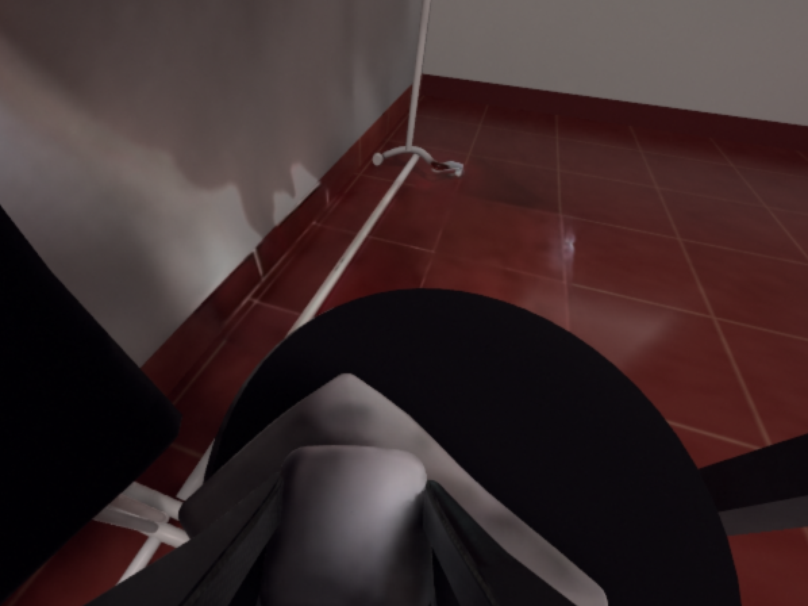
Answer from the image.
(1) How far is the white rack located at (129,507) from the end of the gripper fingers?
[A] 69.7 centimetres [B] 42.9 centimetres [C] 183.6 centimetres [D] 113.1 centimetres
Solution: B
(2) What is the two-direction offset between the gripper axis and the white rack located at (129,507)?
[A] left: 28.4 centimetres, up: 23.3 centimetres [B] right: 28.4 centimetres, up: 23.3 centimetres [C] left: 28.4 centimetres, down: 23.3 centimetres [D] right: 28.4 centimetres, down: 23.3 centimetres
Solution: C
